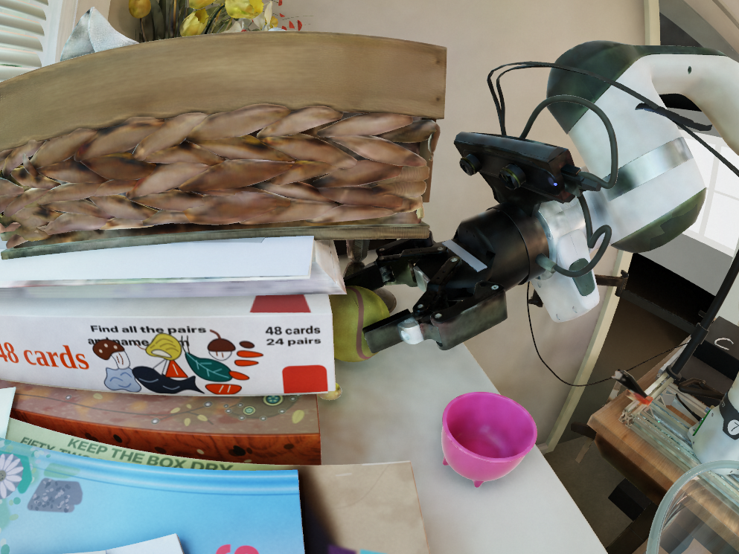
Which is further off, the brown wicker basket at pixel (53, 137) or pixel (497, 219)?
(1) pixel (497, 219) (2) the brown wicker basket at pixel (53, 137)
(1) pixel (497, 219)

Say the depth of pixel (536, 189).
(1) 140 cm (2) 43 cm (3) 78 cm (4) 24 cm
(4) 24 cm

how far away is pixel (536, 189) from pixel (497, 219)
5 cm

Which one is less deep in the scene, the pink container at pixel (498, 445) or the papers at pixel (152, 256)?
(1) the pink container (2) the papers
(2) the papers

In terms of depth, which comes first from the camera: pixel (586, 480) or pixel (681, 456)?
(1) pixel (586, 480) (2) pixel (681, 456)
(2) pixel (681, 456)

